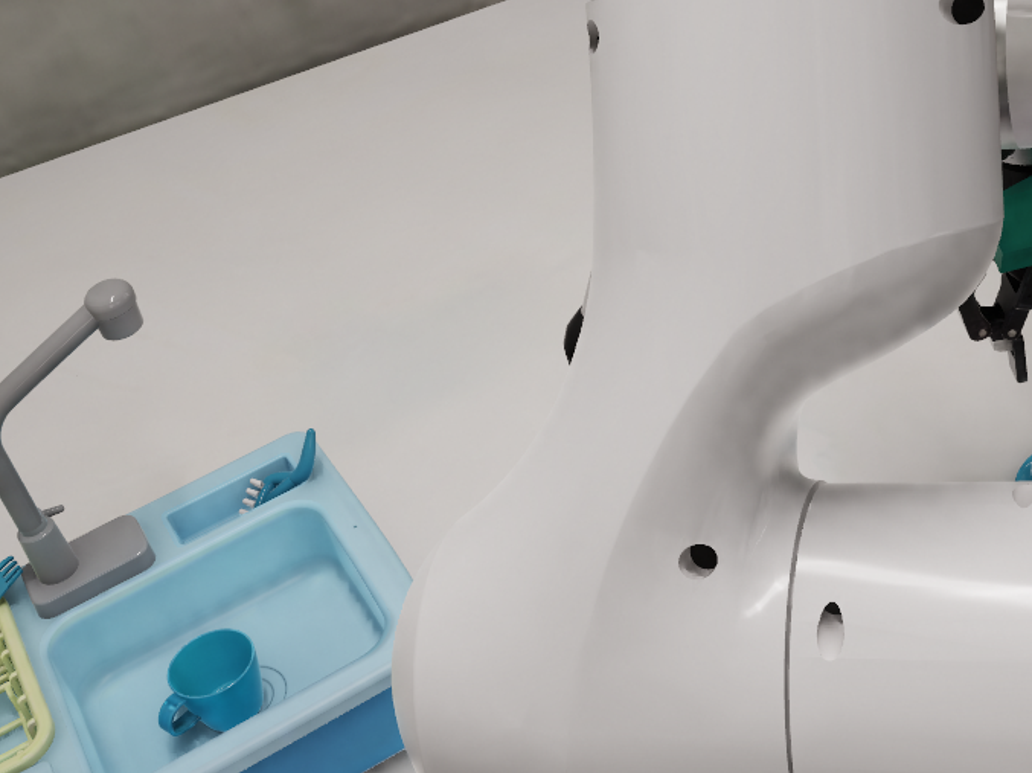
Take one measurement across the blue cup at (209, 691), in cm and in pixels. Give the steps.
Physical size ≈ 6.2 cm
Edges: (203, 634), (213, 728)
Apparent size = √((213 - 203)² + (728 - 634)²) = 95 px
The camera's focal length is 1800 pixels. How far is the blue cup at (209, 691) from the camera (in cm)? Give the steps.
Distance from the camera = focal length × physical size / apparent size = 1800 × 6.2 / 95 = 117.5 cm
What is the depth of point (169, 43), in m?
1.900
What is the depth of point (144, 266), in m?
1.715
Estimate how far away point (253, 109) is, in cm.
191.8
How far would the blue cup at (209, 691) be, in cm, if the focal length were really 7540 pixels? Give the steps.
Distance from the camera = focal length × physical size / apparent size = 7540 × 6.2 / 95 = 492.1 cm
